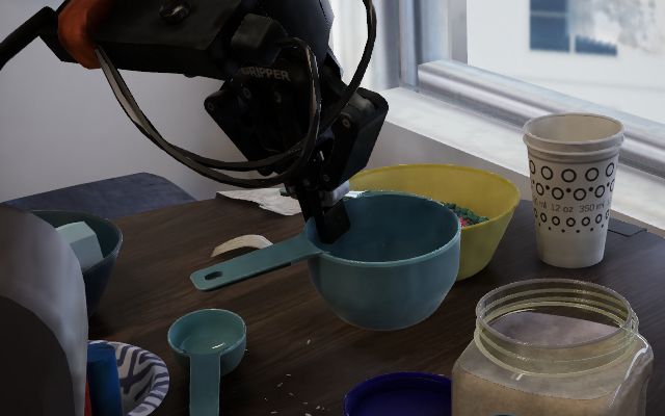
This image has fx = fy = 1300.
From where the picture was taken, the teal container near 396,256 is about 79 cm away.
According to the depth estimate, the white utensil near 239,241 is 123 cm from the camera.
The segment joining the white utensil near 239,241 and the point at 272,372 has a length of 24 cm.
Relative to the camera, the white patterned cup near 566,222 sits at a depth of 115 cm.
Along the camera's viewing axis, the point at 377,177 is 124 cm out.
